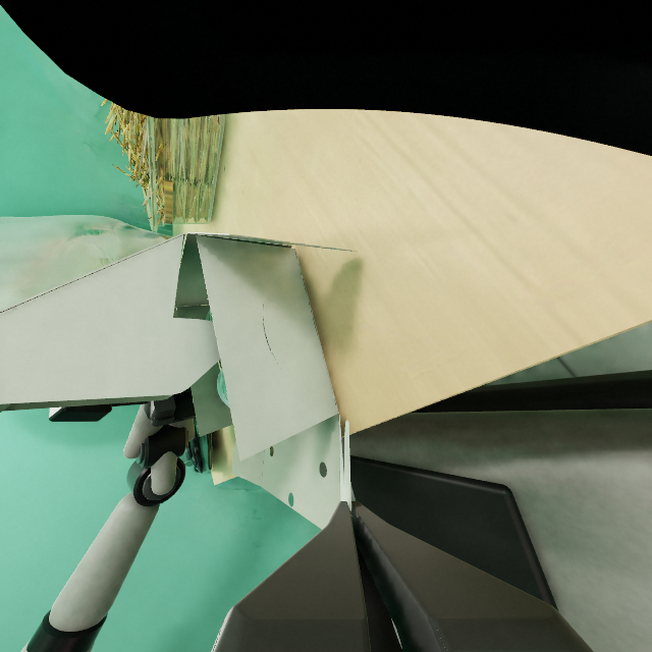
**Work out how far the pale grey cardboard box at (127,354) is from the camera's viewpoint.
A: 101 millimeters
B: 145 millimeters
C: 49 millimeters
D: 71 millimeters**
A

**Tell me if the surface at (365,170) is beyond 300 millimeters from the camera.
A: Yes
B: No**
B

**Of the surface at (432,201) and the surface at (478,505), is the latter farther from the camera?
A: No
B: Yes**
B

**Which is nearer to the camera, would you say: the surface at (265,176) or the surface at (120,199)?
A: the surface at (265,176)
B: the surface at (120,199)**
A

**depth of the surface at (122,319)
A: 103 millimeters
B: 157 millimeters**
A

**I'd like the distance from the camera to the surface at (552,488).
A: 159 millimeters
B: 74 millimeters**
A

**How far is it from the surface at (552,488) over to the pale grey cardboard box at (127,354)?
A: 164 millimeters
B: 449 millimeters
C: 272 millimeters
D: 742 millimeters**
C

